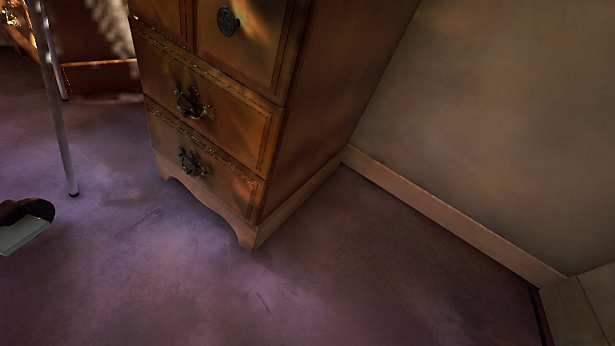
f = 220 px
What distance is pixel 194,63 from the camera at? Say it as you would aloud.
Answer:
thirty-six centimetres
Looking at this photo, what's the depth of the drawer seen at 215,118? Say it as you would aloud.
Answer:
thirty-nine centimetres
Distance to pixel 510,56 exceeds distance to the slim grey pole seen at 47,55 by how much? Say it as you would aloud.
Answer:
eighteen centimetres
Tell me the distance between the drawer seen at 215,118 and pixel 84,54. Say it as you would aloud.
Answer:
eighty centimetres
